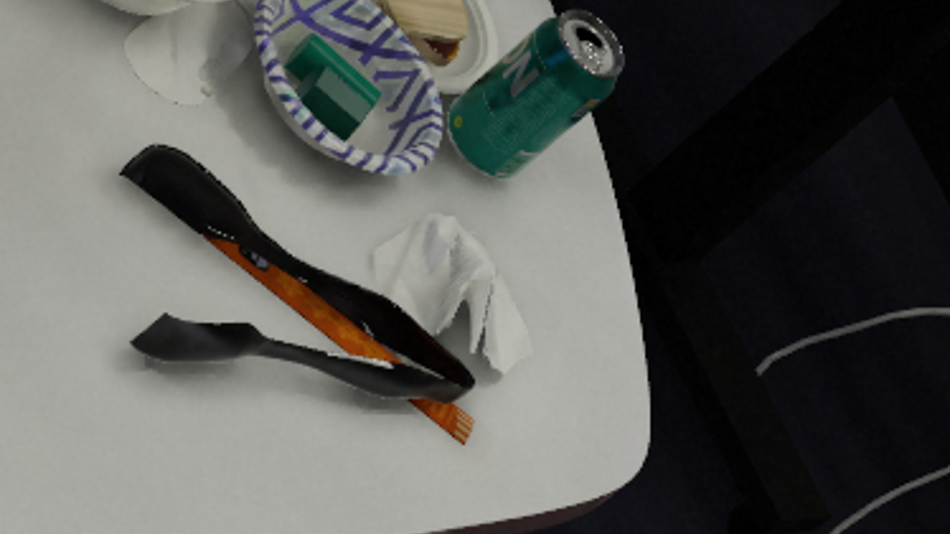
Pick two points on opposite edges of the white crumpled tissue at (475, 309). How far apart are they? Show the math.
True size: about 11.4 cm
Edges: (400, 234), (524, 358)
Size in pixels = sqrt((524 - 400)^2 + (358 - 234)^2) = 175 px
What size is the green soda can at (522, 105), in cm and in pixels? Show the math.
True size: about 13.0 cm
Edges: (462, 159), (609, 28)
Size in pixels = sqrt((609 - 462)^2 + (159 - 28)^2) = 197 px
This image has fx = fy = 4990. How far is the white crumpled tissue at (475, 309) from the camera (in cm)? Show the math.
Depth = focal length * true size / size in pixels = 4990 * 11.4 / 175 = 325.1 cm
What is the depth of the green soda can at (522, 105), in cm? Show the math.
Depth = focal length * true size / size in pixels = 4990 * 13.0 / 197 = 329.3 cm
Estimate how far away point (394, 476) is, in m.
3.07
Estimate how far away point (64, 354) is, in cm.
293.8
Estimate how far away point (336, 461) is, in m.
3.04
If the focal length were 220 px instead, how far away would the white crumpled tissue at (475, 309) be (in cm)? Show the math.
Depth = focal length * true size / size in pixels = 220 * 11.4 / 175 = 14.3 cm
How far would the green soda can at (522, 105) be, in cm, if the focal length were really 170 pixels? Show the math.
Depth = focal length * true size / size in pixels = 170 * 13.0 / 197 = 11.2 cm
